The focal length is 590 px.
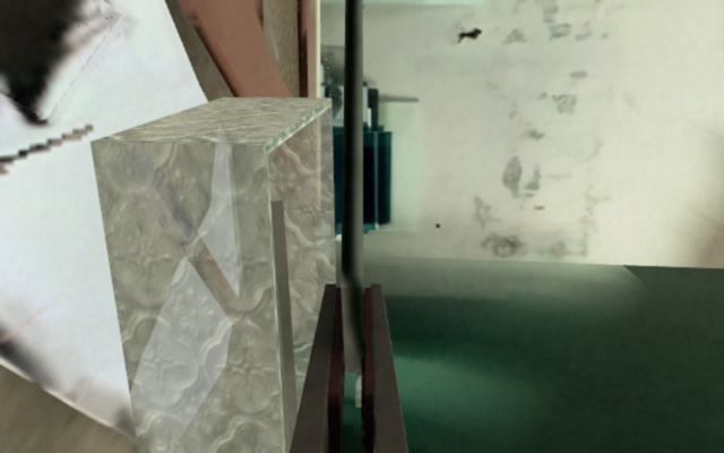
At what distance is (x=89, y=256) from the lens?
20.3 cm

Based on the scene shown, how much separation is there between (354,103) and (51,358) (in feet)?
0.405

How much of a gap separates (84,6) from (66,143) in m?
0.044

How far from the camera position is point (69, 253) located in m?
0.192

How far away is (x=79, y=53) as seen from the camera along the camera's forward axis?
0.615ft

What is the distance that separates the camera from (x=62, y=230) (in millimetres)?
188

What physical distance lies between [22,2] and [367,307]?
5.02 inches

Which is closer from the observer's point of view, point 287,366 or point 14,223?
point 14,223

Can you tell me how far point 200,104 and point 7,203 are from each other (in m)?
0.143

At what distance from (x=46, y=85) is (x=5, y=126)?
1.8 centimetres

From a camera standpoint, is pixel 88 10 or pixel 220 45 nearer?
pixel 88 10

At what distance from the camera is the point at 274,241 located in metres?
0.208

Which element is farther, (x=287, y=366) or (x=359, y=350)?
(x=287, y=366)

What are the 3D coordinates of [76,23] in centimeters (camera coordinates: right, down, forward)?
(-8.9, -6.4, 18.5)

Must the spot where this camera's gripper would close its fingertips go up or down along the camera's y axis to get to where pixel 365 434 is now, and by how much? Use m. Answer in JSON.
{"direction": "down", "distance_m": 0.022}

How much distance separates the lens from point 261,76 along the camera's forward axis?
1.263ft

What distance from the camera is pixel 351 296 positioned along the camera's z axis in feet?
0.439

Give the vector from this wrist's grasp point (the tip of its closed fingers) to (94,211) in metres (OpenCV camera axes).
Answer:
(-0.090, -0.033, 0.013)

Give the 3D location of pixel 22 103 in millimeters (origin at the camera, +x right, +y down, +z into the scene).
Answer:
(-94, -34, 163)

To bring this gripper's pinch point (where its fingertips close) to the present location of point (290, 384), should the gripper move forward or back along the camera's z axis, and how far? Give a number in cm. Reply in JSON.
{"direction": "forward", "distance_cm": 3.5}

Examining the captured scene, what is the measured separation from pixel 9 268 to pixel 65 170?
0.038 meters

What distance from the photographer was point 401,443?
0.123 m

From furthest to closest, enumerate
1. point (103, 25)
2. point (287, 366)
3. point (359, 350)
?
point (287, 366) → point (103, 25) → point (359, 350)

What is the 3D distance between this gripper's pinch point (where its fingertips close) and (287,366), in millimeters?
48

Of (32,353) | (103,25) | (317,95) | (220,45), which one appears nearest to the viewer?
(32,353)

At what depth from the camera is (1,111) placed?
6.30 inches

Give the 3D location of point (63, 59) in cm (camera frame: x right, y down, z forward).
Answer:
(-9.0, -5.1, 18.0)
